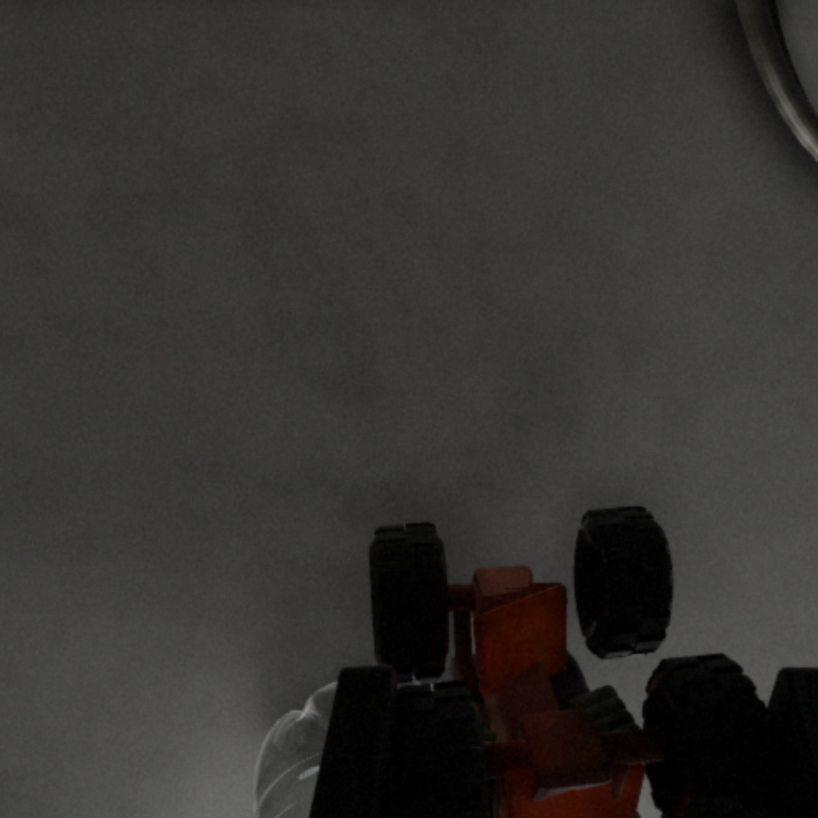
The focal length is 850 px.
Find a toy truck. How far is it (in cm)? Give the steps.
Location: (565, 800)
Edge pixels: (390, 730), (756, 690)
Apparent span = √((756 − 390)² + (730 − 690)²) = 368 px
True span ≈ 5.2 cm
Depth = focal length × true span ÷ apparent span = 850 × 5.2 ÷ 368 = 12.0 cm
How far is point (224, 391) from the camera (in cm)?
15.6
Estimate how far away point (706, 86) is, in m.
0.140
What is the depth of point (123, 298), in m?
0.142
